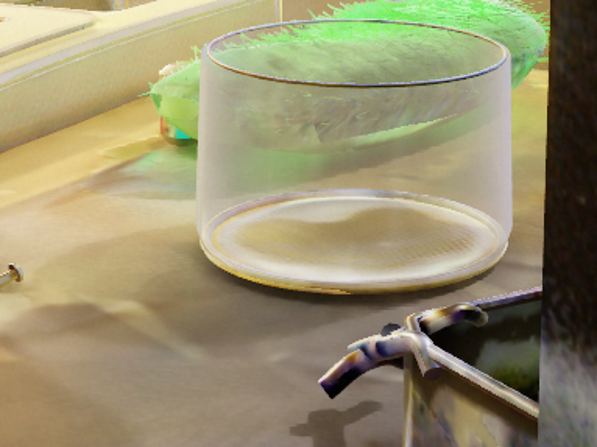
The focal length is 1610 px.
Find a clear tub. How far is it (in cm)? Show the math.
Pixel: (351, 170)
Edges: (198, 156), (510, 156)
Apparent size = 510 - 198 = 312 px
Physical size ~ 10.7 cm
Depth = focal length * physical size / apparent size = 1610 * 10.7 / 312 = 55.2 cm
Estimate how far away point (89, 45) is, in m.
0.763
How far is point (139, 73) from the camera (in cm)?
80.3
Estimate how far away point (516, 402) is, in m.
0.364
